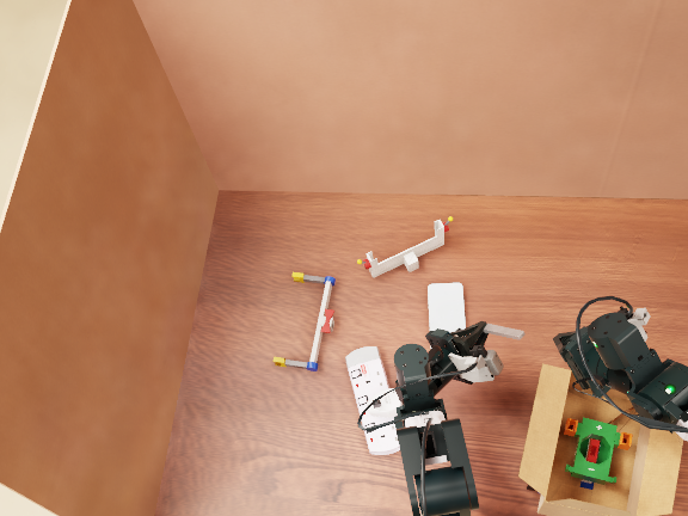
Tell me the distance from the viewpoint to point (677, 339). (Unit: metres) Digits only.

1.72

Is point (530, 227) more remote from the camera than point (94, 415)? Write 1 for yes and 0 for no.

1

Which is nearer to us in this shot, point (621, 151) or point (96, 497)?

point (96, 497)

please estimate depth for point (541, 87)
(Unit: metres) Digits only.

1.55

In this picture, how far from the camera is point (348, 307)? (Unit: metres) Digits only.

1.82

